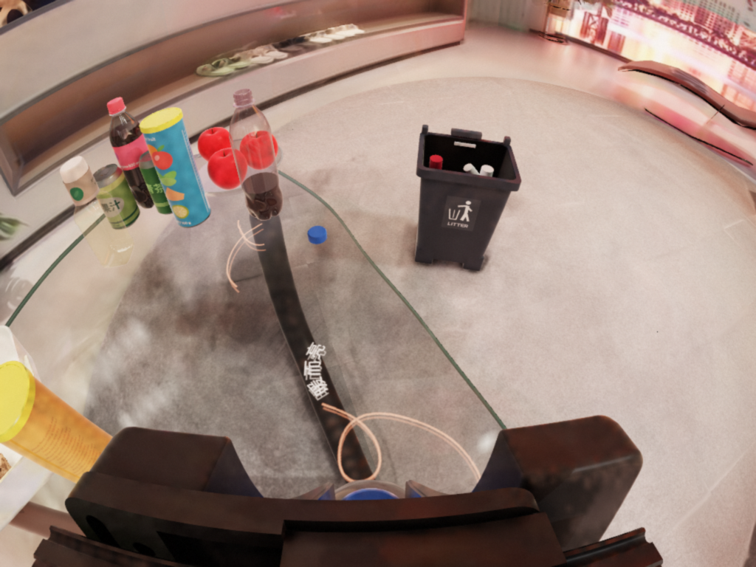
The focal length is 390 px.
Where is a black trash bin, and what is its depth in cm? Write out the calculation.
Position in the image: (456, 229)
Edges: (457, 262), (473, 130)
Apparent size = √((473 - 457)² + (262 - 130)²) = 133 px
True size ≈ 36.0 cm
Depth = focal length · true size / apparent size = 390 · 36.0 / 133 = 105.6 cm
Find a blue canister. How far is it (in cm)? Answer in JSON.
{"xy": [176, 170], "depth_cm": 53.6}
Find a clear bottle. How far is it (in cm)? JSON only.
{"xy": [117, 249], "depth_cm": 53.0}
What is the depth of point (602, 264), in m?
1.098
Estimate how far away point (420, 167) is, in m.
0.848
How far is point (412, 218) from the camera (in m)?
1.228
